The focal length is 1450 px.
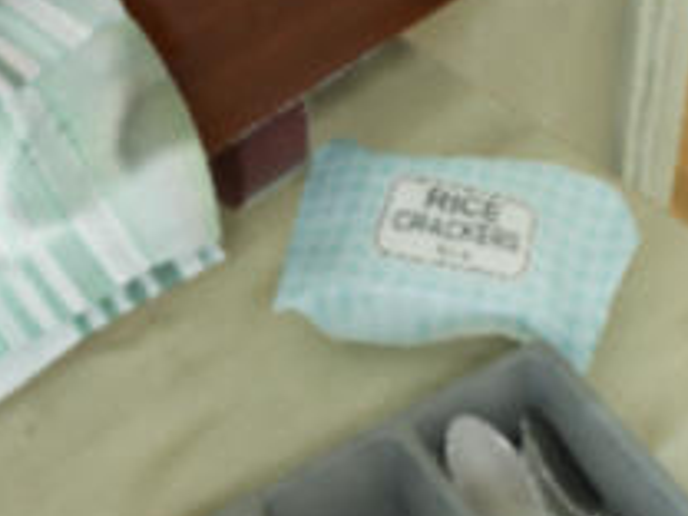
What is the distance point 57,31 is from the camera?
1.662ft

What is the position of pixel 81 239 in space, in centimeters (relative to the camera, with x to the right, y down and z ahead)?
(-8.5, -0.6, 46.8)

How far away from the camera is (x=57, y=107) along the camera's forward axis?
18.98 inches

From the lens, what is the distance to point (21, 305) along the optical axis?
468mm

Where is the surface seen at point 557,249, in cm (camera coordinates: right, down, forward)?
(8.7, -0.3, 59.1)

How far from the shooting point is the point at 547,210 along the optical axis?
60.3 centimetres

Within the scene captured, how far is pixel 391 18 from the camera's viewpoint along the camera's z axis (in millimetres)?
563

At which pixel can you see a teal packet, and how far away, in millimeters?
(527, 243), 588 millimeters

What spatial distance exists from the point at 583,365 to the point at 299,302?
0.12 meters

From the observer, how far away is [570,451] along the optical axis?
1.861ft

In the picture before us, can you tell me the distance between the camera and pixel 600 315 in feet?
1.90

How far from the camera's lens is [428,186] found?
0.61 m
